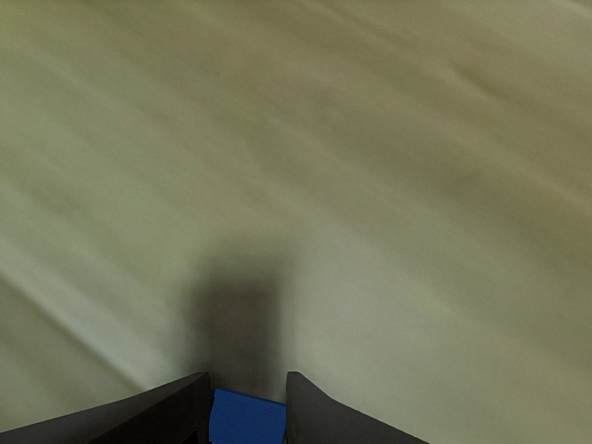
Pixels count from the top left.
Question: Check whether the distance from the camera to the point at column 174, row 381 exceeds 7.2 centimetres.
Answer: yes

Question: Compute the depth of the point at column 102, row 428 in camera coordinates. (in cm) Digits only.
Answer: 5.6

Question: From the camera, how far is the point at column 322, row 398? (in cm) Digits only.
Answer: 7.5

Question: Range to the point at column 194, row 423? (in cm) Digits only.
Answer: 9.1

